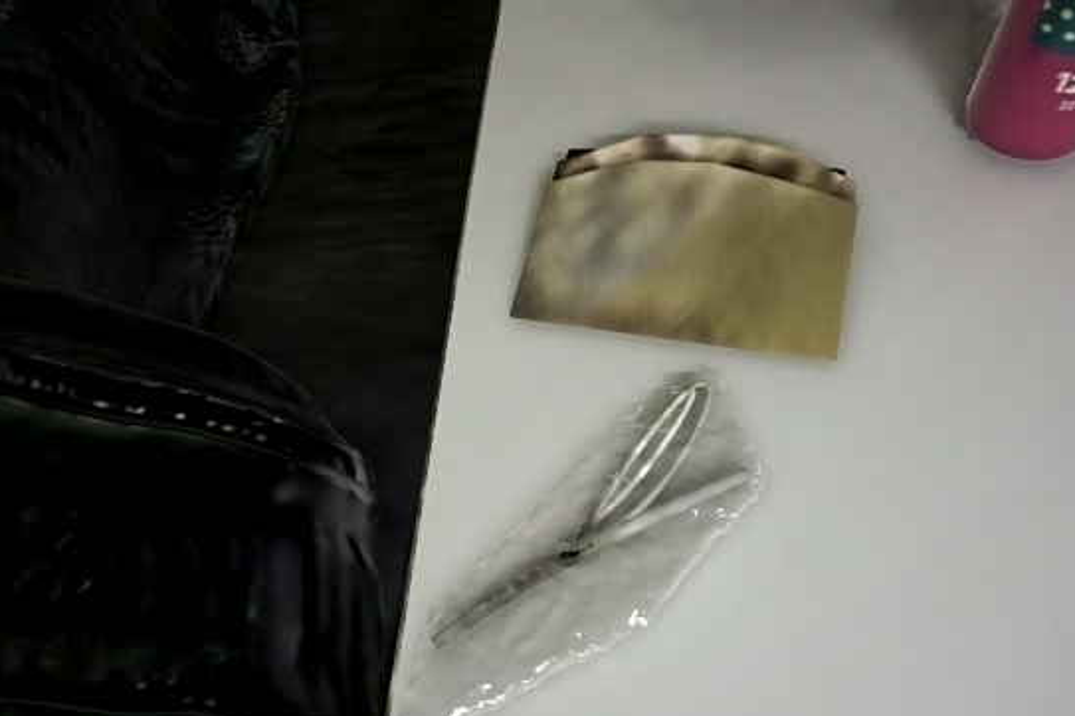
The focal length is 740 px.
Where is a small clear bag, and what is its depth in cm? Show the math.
Position in the image: (585, 592)
Opposite edges: (520, 525), (633, 630)
Size in the image = √((633 - 520)² + (630 - 525)²) = 154 px
Real size ≈ 6.4 cm
Distance = focal length × real size / size in the image = 740 × 6.4 / 154 = 30.8 cm
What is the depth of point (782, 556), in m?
0.308
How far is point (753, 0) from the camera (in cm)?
49.9
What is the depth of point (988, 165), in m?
0.400
